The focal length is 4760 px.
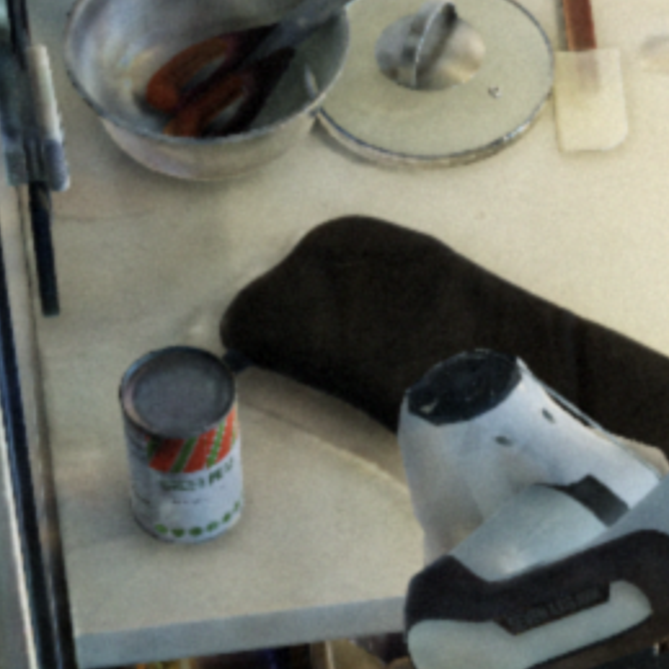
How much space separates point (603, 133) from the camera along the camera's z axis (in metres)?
3.286

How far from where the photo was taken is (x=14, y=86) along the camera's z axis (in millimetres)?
2966

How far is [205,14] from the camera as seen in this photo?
11.000 feet

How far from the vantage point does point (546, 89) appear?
10.841 ft

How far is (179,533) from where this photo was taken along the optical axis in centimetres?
306.4

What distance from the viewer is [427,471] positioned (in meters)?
2.673

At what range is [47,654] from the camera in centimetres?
282.6

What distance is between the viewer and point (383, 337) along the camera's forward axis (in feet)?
10.249
